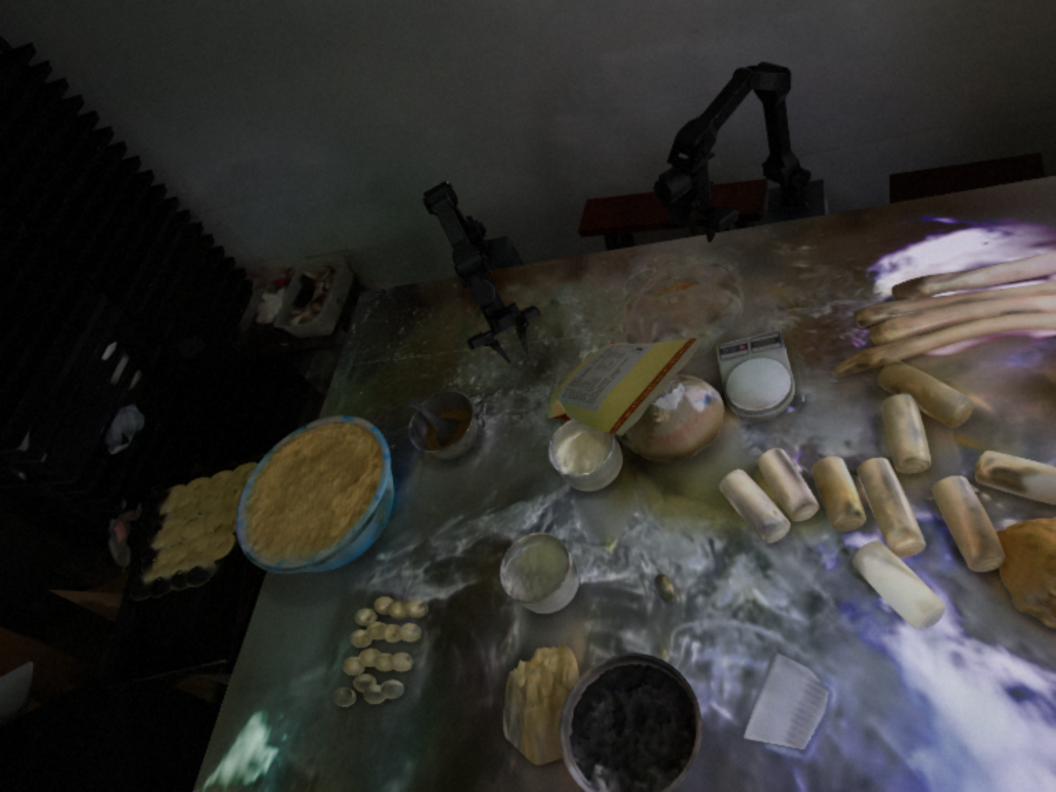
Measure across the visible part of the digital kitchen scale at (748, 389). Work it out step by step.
Real span ~ 14.9 cm
Edge pixels: (723, 386), (790, 369)
Span in pixels = sqrt((790 - 723)**2 + (386 - 369)**2) = 69 px
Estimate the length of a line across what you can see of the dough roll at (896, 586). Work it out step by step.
Real span ~ 7.0 cm
Edge pixels: (884, 599), (912, 571)
Span in pixels = sqrt((912 - 884)**2 + (599 - 571)**2) = 40 px
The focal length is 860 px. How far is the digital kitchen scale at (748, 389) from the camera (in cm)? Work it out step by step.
Distance = focal length * real span / span in pixels = 860 * 14.9 / 69 = 185.7 cm
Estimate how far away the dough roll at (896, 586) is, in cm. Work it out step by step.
Distance = focal length * real span / span in pixels = 860 * 7.0 / 40 = 150.5 cm
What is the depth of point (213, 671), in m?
2.12
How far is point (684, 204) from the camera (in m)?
1.93
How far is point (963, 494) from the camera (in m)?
1.57
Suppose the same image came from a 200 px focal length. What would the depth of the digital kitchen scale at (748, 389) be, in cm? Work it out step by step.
Distance = focal length * real span / span in pixels = 200 * 14.9 / 69 = 43.2 cm
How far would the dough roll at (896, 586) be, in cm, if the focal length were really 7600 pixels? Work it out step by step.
Distance = focal length * real span / span in pixels = 7600 * 7.0 / 40 = 1330.0 cm
